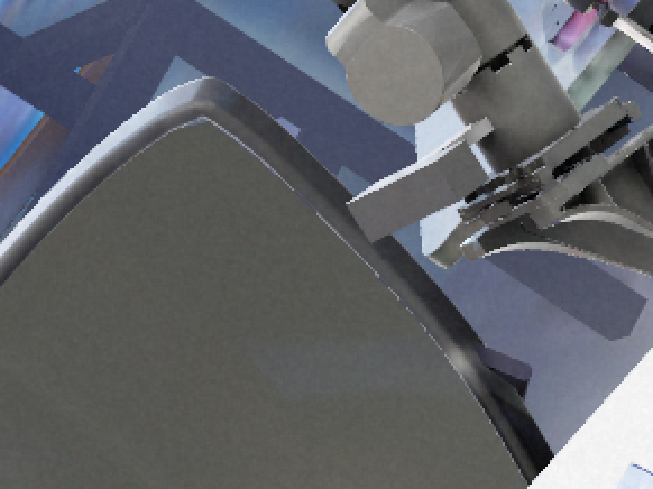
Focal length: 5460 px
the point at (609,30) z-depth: 3.24 meters.
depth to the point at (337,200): 3.48 meters.
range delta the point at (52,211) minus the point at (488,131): 0.65 meters.
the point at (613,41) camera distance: 3.23 meters.
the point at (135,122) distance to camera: 3.54 meters.
